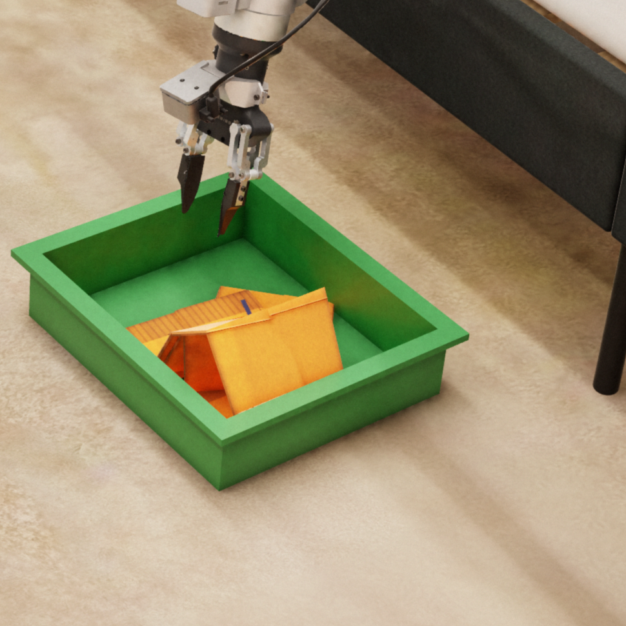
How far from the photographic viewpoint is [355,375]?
2275 mm

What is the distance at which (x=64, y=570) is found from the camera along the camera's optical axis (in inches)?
84.33

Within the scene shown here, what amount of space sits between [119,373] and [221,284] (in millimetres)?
216

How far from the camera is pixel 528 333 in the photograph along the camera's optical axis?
2.49 meters

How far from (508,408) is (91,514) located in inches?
17.39

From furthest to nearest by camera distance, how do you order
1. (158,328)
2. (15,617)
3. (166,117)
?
(166,117) → (158,328) → (15,617)

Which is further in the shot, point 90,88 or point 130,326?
point 90,88

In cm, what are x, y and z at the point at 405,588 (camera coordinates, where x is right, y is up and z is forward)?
(8.2, -24.6, 216.3)

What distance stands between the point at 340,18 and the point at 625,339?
467mm

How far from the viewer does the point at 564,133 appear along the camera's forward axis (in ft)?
7.54

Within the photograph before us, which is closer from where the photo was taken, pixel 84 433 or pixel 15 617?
pixel 15 617

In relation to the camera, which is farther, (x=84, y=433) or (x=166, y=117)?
(x=166, y=117)

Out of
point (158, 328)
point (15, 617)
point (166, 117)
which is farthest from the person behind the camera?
point (166, 117)

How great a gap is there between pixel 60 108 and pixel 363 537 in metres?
0.77

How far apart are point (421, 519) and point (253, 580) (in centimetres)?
18.2

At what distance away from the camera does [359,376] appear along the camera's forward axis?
2.27m

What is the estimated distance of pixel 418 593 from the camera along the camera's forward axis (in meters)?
2.16

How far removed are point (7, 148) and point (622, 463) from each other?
2.592 ft

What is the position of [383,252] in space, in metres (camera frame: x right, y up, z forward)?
(0.075, 0.064, 2.579)

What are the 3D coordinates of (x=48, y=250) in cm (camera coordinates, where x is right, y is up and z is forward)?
(-26.0, 6.1, 239.1)

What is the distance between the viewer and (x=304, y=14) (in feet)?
9.75

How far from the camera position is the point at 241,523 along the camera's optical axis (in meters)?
2.21

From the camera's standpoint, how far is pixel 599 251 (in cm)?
261.8
